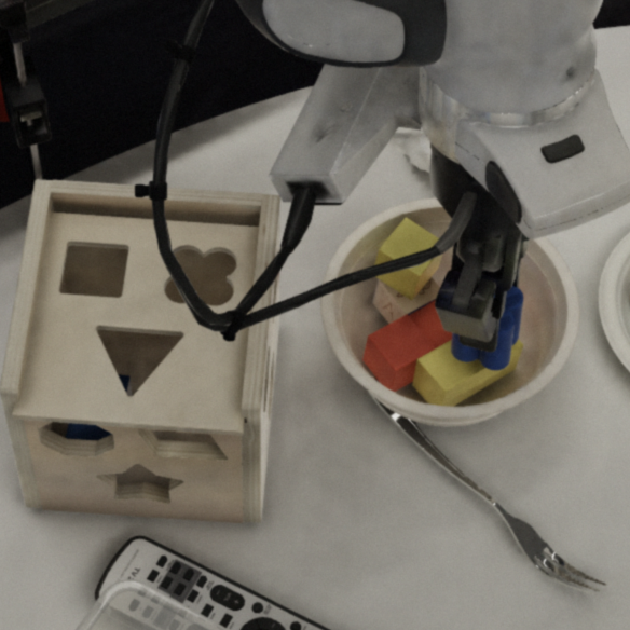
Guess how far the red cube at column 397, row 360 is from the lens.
1.22 m
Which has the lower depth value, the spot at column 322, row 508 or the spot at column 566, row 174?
the spot at column 566, row 174
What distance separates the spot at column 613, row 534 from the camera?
1.21 m
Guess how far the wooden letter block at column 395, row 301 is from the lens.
1.25 m
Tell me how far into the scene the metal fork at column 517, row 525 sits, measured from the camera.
1.20 m
